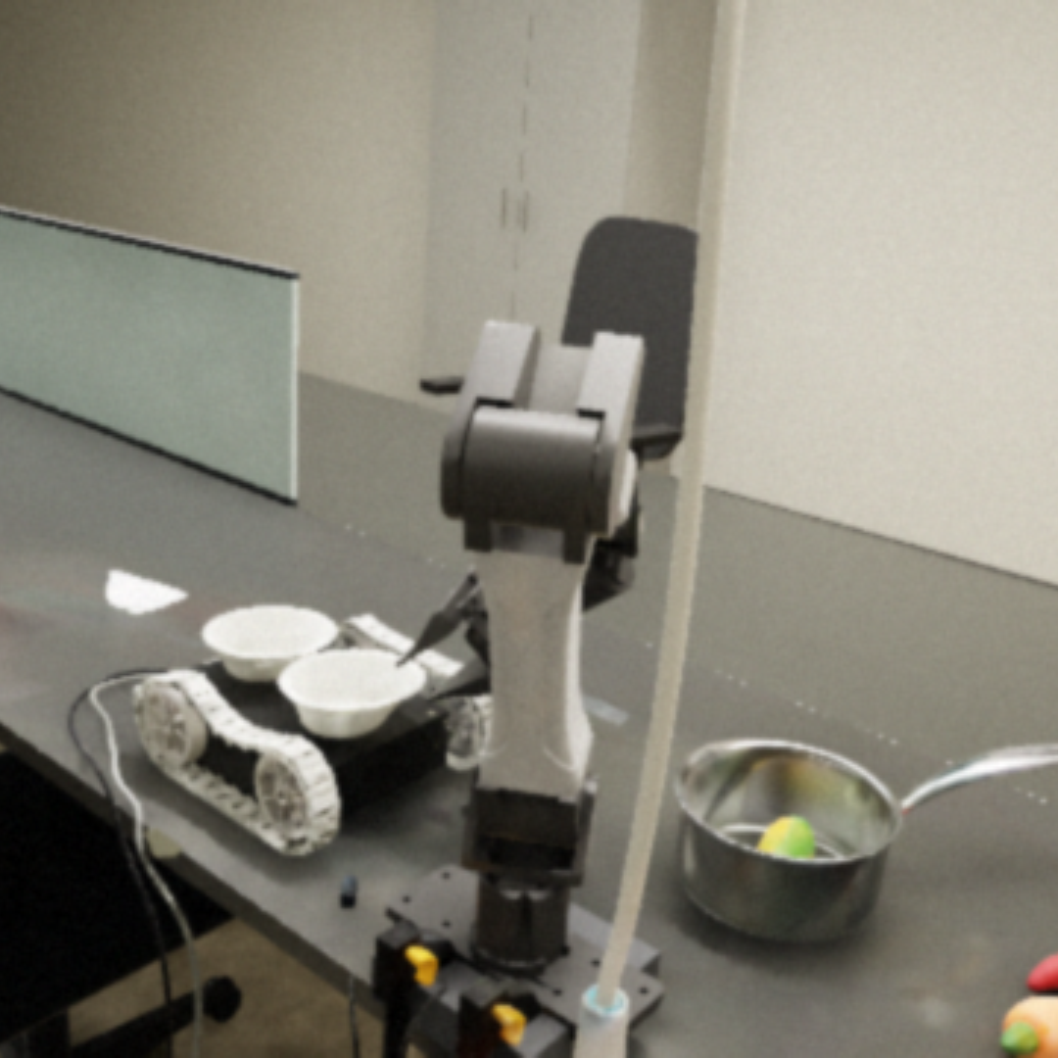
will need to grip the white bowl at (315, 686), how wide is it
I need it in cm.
~10.3 centimeters

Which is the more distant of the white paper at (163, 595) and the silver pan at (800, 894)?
the white paper

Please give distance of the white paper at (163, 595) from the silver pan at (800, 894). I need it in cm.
~88.1 centimeters

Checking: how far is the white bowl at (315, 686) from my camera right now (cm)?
~106.0 centimeters

